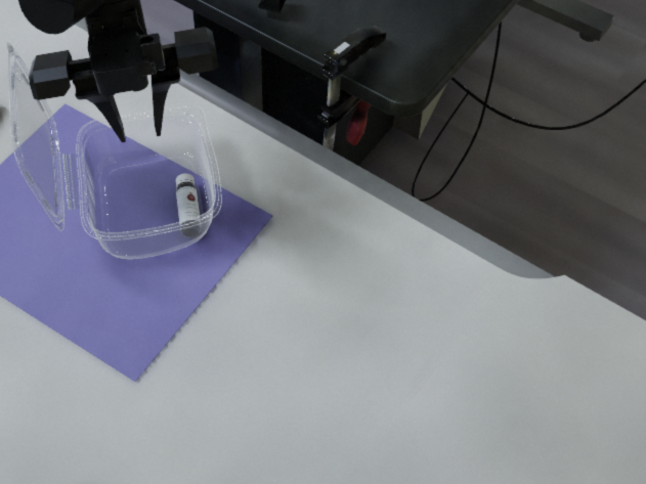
Q1. How far does the clear plastic container at 137,219 sit from the bottle at 187,199? In cm, please. Digits only.
A1. 6.7

Q2. The bottle at 187,199 vs the spot at pixel 641,151: is the first one nearer the camera? Reply YES or NO.
A2. YES

Q3. Determine the additional camera distance of the spot at pixel 415,251 over the spot at pixel 468,479. In cm, please. Digits only.
A3. 15.7

Q4. What is the distance between the camera and the clear plastic container at 137,219? In cm, please. Digits only.
A4. 118.6

Q5. Work out how far the spot at pixel 228,320 is from the spot at pixel 489,121. In cm, please. Digits only.
A5. 128.5

